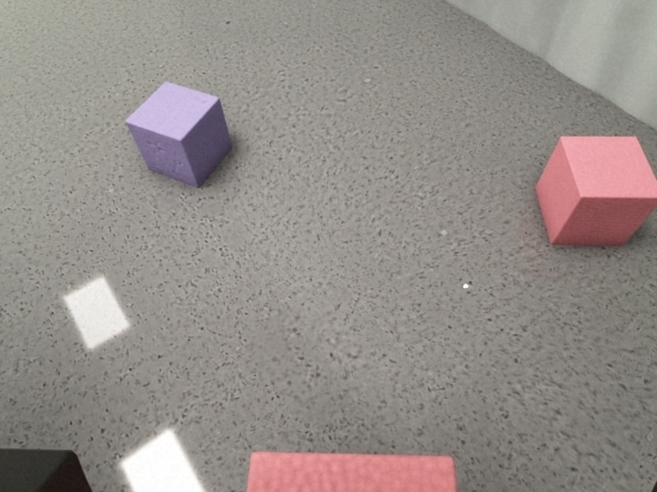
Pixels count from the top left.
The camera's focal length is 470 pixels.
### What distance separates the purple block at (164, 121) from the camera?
Estimated at 354 millimeters.

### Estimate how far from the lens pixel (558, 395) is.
Around 285 millimeters.

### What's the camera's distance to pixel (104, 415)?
286 millimeters or so.

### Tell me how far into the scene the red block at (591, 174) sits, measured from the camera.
The depth is 310 millimeters.

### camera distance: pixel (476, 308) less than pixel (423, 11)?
yes

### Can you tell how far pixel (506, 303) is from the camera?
It's roughly 320 millimeters from the lens.

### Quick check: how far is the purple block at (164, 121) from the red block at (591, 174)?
Estimated: 301 millimeters.

